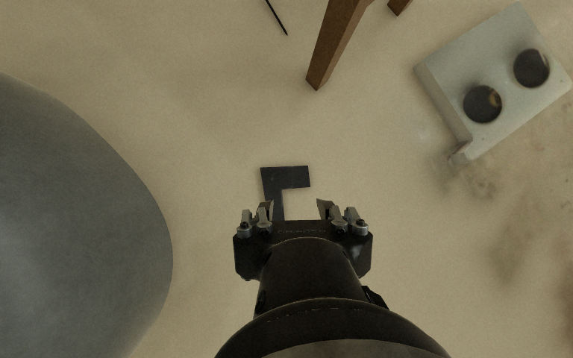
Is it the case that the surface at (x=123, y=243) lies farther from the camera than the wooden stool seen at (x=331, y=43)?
No
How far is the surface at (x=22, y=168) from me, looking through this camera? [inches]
It's about 6.4 inches away.
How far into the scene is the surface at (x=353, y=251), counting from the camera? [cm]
About 10.5 centimeters.
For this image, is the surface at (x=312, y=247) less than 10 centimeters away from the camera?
Yes
